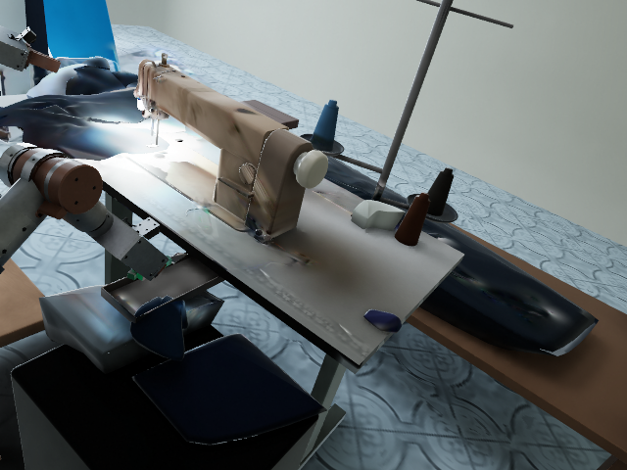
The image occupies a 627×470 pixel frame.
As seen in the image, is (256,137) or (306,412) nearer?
(306,412)

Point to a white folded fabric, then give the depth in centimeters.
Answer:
(375, 218), 109.6 centimeters

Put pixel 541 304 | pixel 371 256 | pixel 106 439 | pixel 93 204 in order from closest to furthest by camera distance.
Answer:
1. pixel 93 204
2. pixel 106 439
3. pixel 371 256
4. pixel 541 304

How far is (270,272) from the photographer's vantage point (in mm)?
854

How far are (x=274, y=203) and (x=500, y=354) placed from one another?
0.892 meters

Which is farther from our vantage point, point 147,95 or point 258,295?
point 147,95

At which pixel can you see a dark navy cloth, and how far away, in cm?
[156,330], 71.4 cm

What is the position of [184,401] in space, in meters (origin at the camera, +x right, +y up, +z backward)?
(-0.198, -0.257, -0.686)

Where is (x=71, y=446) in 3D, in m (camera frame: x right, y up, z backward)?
(-0.340, -0.296, -0.626)

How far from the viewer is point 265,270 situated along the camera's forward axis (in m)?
0.854

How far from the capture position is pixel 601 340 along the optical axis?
1.554 meters

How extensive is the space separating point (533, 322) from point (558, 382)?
181mm

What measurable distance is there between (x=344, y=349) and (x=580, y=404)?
0.921 m

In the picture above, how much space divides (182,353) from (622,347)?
154.9 cm

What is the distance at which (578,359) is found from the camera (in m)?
1.427

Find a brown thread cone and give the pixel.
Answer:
(418, 212)

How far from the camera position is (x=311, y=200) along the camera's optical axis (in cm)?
115.1

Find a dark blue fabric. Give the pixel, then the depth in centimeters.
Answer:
[191,394], 69.5 centimeters

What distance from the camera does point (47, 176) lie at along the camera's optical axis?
0.463 m

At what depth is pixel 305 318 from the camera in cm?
76.9

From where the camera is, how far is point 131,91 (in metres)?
1.310
